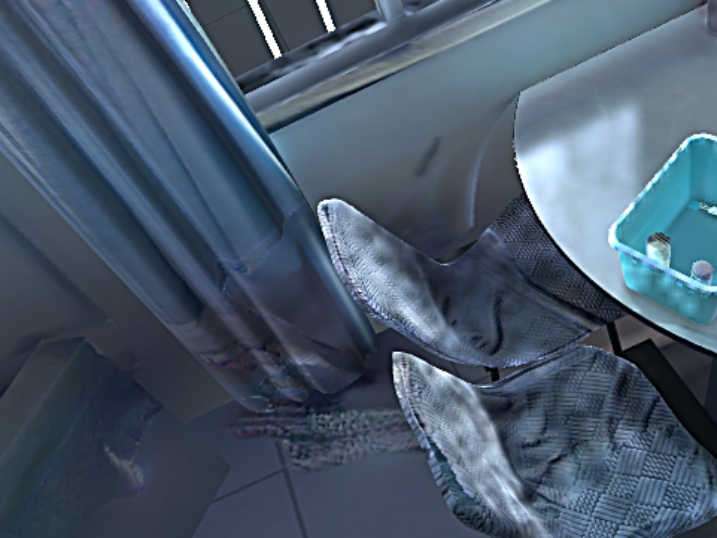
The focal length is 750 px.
Between the point at (x=46, y=42) and the chair at (x=559, y=476), the one lying at greater depth is the chair at (x=559, y=476).
The z-distance from the camera to the point at (x=438, y=35) is 5.7 ft.
Out of the point at (x=67, y=14) and the point at (x=438, y=497), the one further from the camera is the point at (x=438, y=497).
The camera sees the point at (x=276, y=100) at a depth of 5.7 ft.
The distance from the point at (x=67, y=14) to the chair at (x=559, y=476) is 4.3 ft.
The camera depth at the point at (x=227, y=364) is 6.6 ft.
The point at (x=300, y=511) sits 7.4 ft from the camera.
As the crow flies, the point at (x=227, y=364) to the point at (x=438, y=497) is 2.3 ft.
